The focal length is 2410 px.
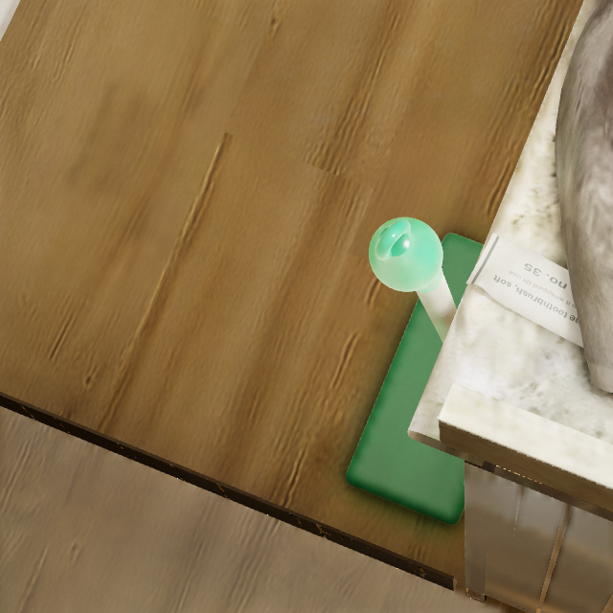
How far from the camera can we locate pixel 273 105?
7.417ft

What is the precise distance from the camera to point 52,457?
220.3cm

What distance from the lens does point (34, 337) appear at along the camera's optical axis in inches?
87.73

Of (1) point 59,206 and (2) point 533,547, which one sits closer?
(2) point 533,547

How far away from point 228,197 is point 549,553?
721mm

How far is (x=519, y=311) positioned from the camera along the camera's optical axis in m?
1.351

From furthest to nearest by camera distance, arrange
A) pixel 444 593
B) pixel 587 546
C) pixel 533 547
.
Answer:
pixel 444 593 → pixel 533 547 → pixel 587 546

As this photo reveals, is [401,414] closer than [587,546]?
No

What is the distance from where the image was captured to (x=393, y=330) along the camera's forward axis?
86.89 inches

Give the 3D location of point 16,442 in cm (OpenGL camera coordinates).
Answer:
(-26.5, -12.4, -220.8)

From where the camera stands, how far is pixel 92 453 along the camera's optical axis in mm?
2201

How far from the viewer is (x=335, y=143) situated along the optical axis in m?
2.249

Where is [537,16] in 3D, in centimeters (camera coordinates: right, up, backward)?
(21.7, 27.2, -226.2)

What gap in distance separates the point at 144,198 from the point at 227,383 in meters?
0.193

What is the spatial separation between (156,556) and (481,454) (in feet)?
2.940

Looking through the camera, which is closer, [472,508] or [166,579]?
[472,508]

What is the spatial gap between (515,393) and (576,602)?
533mm

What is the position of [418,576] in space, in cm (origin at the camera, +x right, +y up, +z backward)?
(10.0, -24.1, -215.3)

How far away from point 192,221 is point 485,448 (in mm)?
977

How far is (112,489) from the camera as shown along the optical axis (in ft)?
7.194

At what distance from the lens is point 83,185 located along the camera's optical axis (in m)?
2.257

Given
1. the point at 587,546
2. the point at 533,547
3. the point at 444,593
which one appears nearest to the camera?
the point at 587,546

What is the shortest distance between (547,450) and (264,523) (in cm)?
93.8
